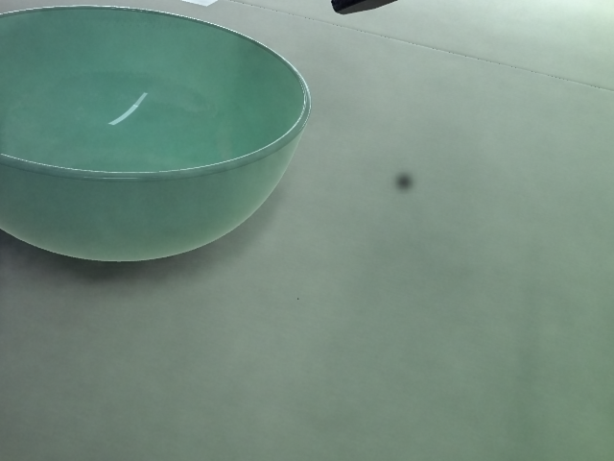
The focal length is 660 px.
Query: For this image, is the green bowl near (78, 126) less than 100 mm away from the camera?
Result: Nope.
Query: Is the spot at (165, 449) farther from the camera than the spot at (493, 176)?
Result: Nope.
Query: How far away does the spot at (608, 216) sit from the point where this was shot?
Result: Around 319 mm.
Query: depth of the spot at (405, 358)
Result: About 222 mm from the camera.
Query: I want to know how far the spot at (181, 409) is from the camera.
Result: Around 191 mm.
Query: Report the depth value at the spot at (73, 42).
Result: Roughly 276 mm from the viewpoint.
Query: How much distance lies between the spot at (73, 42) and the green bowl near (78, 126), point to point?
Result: The distance is about 34 mm.
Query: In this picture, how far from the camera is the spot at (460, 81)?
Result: It's about 429 mm away.
